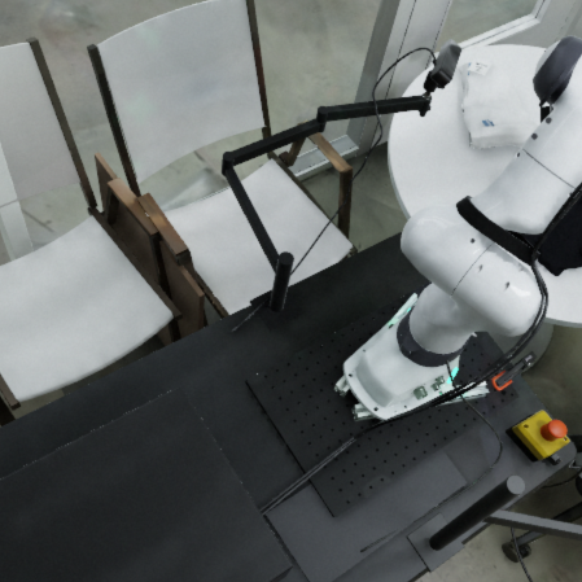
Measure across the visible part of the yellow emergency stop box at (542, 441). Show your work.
True size ≈ 11.1 cm
Edges: (522, 419), (561, 462)
Size in the image = √((561 − 522)² + (462 − 419)²) = 58 px
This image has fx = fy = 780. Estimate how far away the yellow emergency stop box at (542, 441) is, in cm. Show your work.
Distance from the camera = focal length × true size / size in the image = 780 × 11.1 / 58 = 149.3 cm
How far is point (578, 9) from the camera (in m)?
3.044
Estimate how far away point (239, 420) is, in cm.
141.5
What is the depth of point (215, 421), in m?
1.404
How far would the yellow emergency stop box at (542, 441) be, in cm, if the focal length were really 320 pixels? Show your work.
Distance from the camera = focal length × true size / size in the image = 320 × 11.1 / 58 = 61.2 cm
